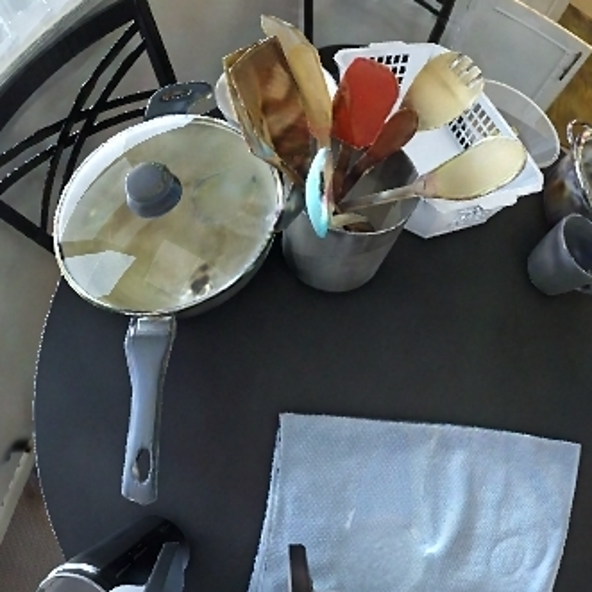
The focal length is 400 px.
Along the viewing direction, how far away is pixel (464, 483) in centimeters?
41.0

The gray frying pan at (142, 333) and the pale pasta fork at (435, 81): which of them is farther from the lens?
gray frying pan

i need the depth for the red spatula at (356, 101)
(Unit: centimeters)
35.2

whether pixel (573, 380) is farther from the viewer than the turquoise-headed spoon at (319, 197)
yes

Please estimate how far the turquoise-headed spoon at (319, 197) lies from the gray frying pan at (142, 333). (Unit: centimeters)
26.3

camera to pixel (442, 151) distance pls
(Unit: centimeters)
56.7

